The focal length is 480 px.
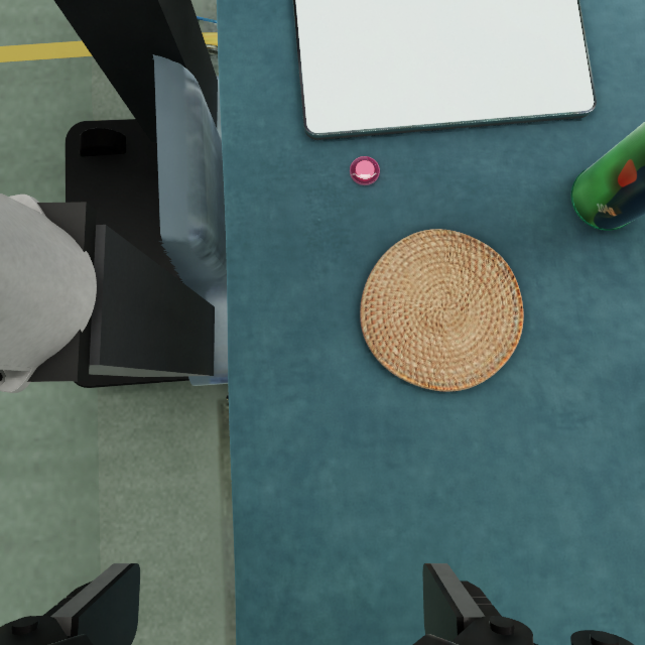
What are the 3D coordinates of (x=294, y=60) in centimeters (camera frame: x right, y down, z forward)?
(-2.9, -27.4, 49.9)

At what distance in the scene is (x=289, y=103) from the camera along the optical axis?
0.493m

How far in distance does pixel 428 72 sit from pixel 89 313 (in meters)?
0.413

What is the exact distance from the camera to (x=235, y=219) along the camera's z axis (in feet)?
1.561

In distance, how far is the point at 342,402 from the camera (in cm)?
45.3

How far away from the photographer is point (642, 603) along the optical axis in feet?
1.414

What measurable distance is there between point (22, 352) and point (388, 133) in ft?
1.304

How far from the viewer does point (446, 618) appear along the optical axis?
0.381 feet

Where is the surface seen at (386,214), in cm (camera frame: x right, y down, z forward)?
(6.4, -10.9, 47.8)

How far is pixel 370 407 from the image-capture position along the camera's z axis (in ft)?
1.484

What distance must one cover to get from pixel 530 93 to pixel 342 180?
0.213m

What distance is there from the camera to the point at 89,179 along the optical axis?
117.1 cm

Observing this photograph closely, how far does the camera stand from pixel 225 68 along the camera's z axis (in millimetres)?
497

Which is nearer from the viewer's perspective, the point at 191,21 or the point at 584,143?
the point at 584,143

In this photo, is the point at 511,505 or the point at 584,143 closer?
the point at 511,505

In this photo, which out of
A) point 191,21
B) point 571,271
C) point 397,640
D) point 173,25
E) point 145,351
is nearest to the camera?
point 397,640

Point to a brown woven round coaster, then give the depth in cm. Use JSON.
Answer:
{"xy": [470, 329], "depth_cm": 45.5}

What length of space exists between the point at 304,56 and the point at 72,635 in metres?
0.515
